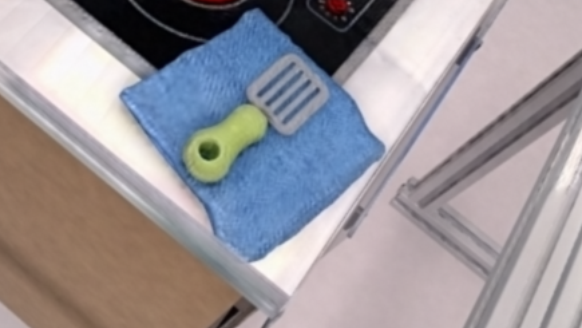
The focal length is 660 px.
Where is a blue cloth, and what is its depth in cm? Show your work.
Position in the image: (262, 210)
Endpoints: (200, 45), (317, 215)
Apparent size = √((317 − 200)² + (215 − 45)²) = 206 px
Real size ≈ 10.3 cm
Distance = focal length × real size / apparent size = 660 × 10.3 / 206 = 33.0 cm
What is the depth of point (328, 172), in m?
0.332
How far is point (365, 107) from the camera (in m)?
0.365
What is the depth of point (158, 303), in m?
0.447
